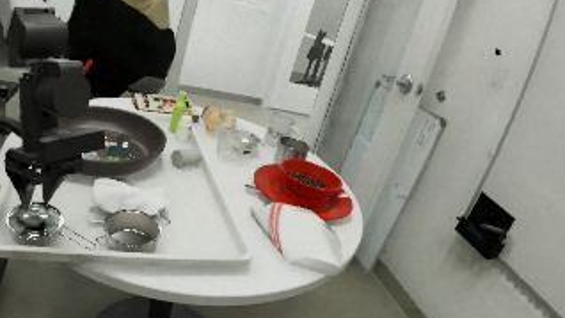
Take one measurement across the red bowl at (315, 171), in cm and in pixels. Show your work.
Physical span ~ 14.0 cm
Edge pixels: (281, 167), (333, 193)
Span in the image = sqrt((333 - 281)**2 + (193 - 167)**2) = 58 px
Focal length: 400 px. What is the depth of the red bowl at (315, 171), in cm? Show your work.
Depth = focal length * physical span / span in the image = 400 * 14.0 / 58 = 96.6 cm
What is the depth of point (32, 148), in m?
0.462
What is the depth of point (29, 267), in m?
1.349
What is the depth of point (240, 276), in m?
0.655
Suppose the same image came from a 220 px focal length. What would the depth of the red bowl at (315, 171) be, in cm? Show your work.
Depth = focal length * physical span / span in the image = 220 * 14.0 / 58 = 53.1 cm
